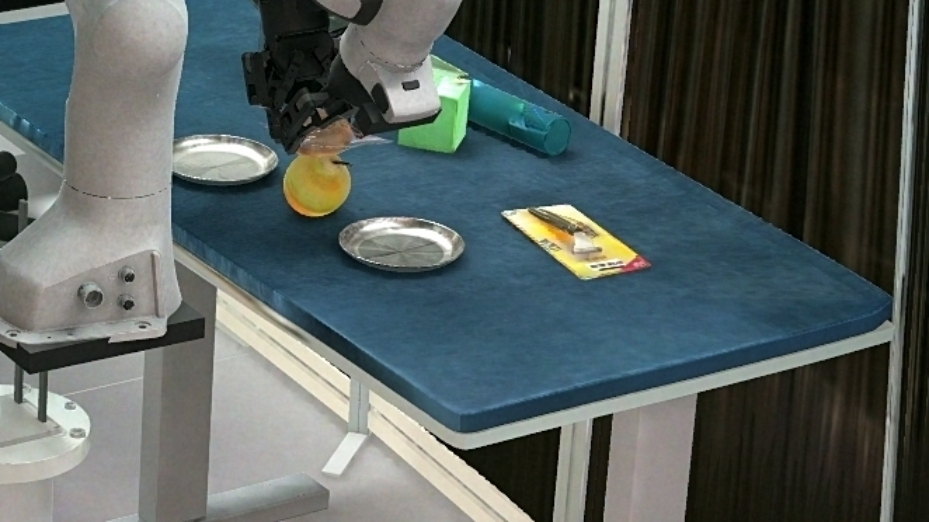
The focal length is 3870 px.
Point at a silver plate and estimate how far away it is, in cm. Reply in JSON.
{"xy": [393, 250], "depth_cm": 423.5}
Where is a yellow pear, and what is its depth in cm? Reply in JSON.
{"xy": [306, 180], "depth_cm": 427.3}
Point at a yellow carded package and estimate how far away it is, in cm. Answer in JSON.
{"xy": [574, 233], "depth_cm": 424.8}
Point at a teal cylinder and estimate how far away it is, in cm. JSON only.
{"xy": [496, 118], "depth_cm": 455.8}
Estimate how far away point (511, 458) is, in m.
5.077
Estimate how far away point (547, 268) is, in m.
4.226
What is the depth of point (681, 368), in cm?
403.1
